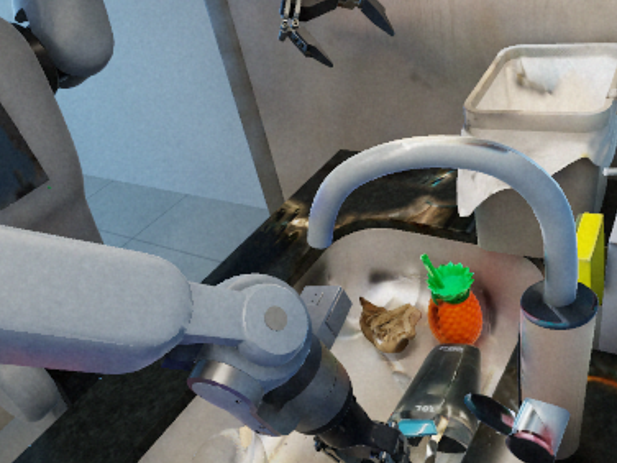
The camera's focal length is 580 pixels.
- proximity winner the steel tap near 539,378 vs pixel 0,373: steel tap near 539,378
- pixel 64,25 or the tap spout near 560,256 in front: tap spout near 560,256
- the steel tap near 539,378 ↔ pixel 64,25 distance (inches): 28
- estimated depth of pixel 489,146 (inches): 15
